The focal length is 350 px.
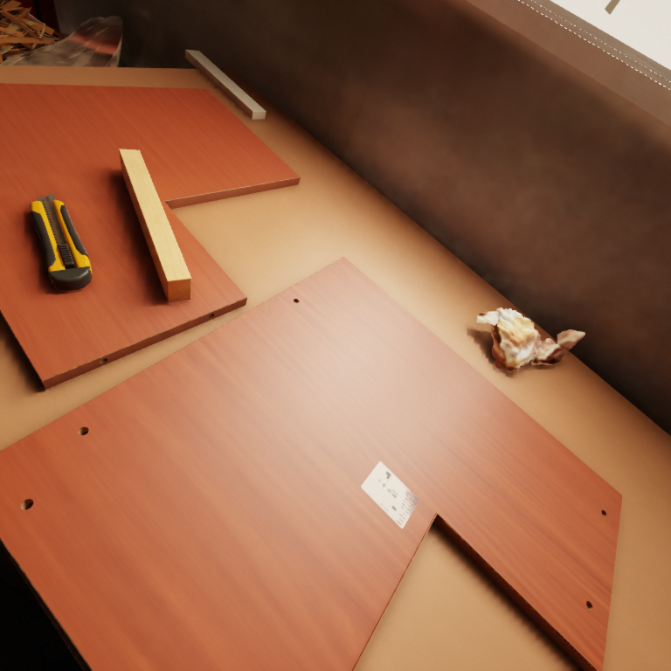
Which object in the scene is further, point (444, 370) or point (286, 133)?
point (286, 133)

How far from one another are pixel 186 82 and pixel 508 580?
108.5cm

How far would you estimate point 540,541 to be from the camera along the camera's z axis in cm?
41.3

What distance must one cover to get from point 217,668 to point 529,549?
1.113 ft

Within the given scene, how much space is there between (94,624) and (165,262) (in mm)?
337

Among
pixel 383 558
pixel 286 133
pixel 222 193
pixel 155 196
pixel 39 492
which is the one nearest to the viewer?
pixel 39 492

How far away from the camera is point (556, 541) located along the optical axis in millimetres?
420

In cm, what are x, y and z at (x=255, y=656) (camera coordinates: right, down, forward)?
(-6.2, 24.9, 27.2)

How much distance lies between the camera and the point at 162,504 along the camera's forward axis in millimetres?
309

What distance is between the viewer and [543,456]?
49.0 cm

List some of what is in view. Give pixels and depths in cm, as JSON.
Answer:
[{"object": "yellow utility knife", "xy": [62, 246], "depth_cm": 40.1}, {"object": "light wood block", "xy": [140, 188], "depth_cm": 47.4}, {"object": "long narrow white strip", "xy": [240, 98], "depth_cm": 81.4}, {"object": "crumpled paper", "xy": [517, 331], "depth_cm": 57.9}]

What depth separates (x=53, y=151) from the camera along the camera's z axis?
0.513 metres

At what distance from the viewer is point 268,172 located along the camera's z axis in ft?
2.209

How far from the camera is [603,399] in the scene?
0.643m

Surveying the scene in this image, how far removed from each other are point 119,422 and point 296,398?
0.586 ft

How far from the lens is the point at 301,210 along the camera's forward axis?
2.198 ft

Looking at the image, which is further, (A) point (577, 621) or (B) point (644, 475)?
(B) point (644, 475)

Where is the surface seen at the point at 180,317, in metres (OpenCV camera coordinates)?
(-0.187, -0.022, 0.424)
